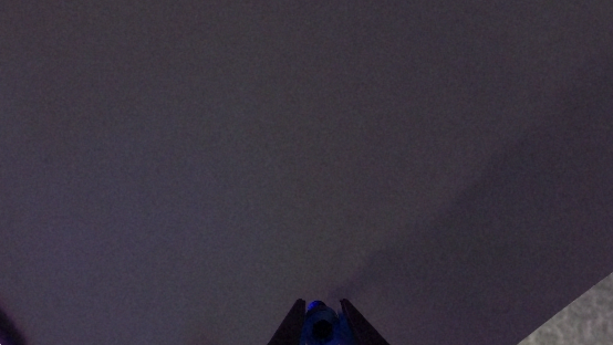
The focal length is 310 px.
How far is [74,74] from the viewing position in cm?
15.2

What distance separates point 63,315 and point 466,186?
0.185m

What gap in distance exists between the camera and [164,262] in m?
0.138

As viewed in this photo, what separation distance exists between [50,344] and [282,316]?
98 millimetres

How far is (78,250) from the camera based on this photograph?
13.9 centimetres

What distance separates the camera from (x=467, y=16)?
15.4 centimetres

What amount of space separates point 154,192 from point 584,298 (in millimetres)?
1155

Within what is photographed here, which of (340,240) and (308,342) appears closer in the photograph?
(308,342)

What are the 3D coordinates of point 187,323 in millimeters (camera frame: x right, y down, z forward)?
(-50, 64, 134)

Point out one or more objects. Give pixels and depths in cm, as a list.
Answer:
- small blue cylinder (320, 337): 10.1 cm

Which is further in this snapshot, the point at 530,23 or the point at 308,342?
the point at 530,23

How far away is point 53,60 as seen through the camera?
153 mm

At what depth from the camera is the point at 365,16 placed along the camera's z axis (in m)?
0.155

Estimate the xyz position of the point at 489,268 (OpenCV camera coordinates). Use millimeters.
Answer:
(80, 42, 136)

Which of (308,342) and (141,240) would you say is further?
(141,240)

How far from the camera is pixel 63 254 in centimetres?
13.9

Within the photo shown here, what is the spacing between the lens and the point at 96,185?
14.4cm

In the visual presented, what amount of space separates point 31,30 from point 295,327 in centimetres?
18.9
